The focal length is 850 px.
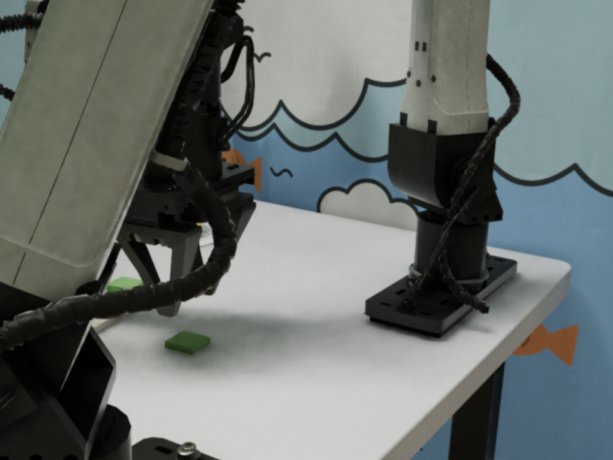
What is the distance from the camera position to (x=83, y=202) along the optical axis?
31.5 centimetres

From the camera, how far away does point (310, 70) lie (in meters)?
1.001

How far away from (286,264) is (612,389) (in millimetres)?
370

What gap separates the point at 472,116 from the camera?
68.7cm

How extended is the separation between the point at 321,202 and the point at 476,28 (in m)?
0.391

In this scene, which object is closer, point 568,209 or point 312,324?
point 312,324

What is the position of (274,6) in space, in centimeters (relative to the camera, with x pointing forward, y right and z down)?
(100.4, -3.8, -26.4)

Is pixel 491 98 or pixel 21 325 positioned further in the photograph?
pixel 491 98

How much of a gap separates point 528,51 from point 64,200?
2.151 ft

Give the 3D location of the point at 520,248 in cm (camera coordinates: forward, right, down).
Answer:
(91.2, 22.9, 1.9)

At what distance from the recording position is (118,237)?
0.598 meters

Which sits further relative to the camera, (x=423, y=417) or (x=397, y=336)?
(x=397, y=336)

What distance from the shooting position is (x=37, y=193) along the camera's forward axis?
12.29 inches

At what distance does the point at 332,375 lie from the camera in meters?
0.608

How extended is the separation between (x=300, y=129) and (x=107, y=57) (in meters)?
0.728

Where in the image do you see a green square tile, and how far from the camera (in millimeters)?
(193,346), 631 millimeters

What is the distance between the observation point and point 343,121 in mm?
989

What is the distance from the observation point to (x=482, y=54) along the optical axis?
68.7cm
